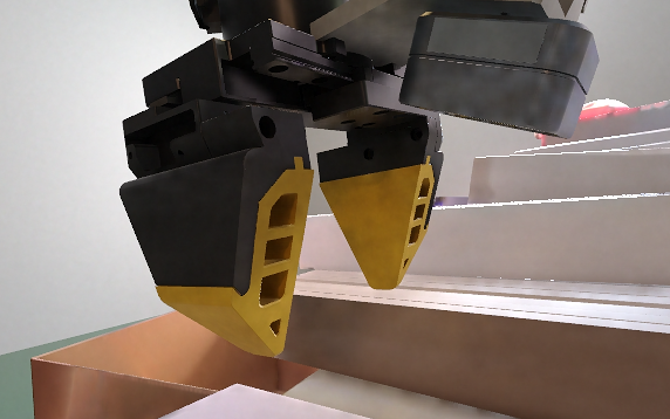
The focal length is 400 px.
The spot at column 166, row 77 or the flat cardboard packaging near column 586, row 227: which one is nearer the camera? Reply in plain English.
Answer: the spot at column 166, row 77
I need to know which of the spot at column 353, row 172 and the spot at column 567, row 174 is farther from the camera. Reply in plain English.
Answer: I'd go with the spot at column 567, row 174.
Depth reading at the spot at column 227, row 145 (inches)? Round it. Reply in plain English.
Answer: It's 4 inches away.
What distance separates the spot at column 197, row 194 from the camera (inches)? Round it. Reply in plain English.
Answer: Approximately 4 inches.
